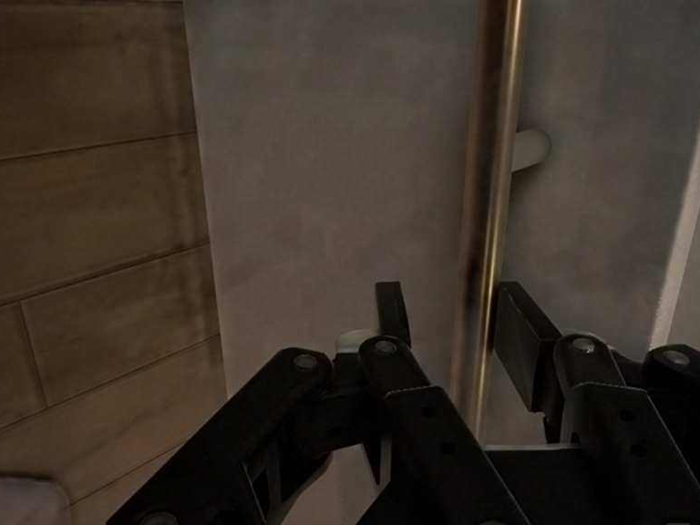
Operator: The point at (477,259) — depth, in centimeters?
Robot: 15.4 cm
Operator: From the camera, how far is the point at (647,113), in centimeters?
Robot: 14.2 cm
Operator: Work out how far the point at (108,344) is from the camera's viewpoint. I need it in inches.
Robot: 36.3 in
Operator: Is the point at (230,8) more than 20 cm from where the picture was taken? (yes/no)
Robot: yes
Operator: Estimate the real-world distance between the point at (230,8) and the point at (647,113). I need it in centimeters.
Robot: 18.5 cm
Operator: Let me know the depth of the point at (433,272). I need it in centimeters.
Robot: 20.8 cm
